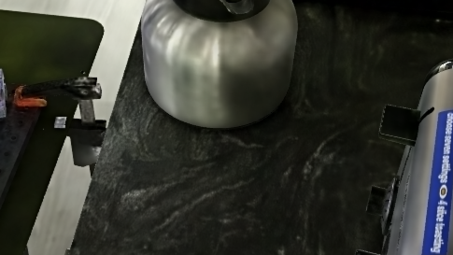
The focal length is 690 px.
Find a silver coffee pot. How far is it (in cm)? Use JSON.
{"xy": [242, 21], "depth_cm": 67.2}
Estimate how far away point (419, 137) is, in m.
0.521
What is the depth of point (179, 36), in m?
0.669
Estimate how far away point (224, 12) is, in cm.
66.2
